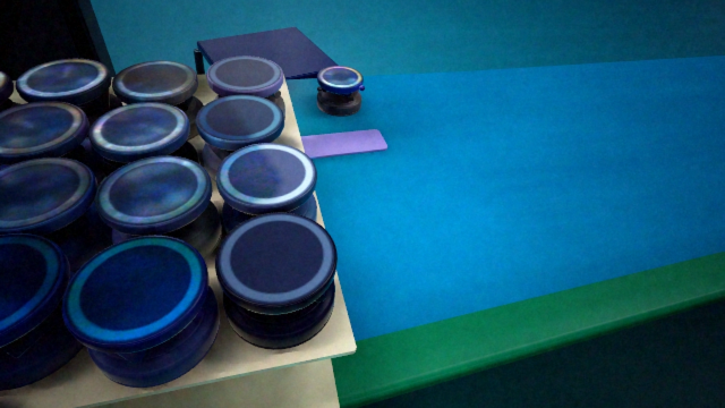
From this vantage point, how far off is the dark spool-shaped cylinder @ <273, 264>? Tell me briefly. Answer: About 20.6 centimetres from the camera.
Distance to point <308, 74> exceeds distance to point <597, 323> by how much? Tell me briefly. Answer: About 68.6 centimetres.
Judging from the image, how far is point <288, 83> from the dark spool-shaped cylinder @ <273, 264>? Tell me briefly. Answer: Close to 45.2 centimetres.
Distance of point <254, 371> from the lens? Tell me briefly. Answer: Approximately 21.3 centimetres.
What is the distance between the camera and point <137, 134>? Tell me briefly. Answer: Looks like 26.9 centimetres.
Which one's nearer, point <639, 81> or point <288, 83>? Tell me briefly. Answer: That would be point <288, 83>.
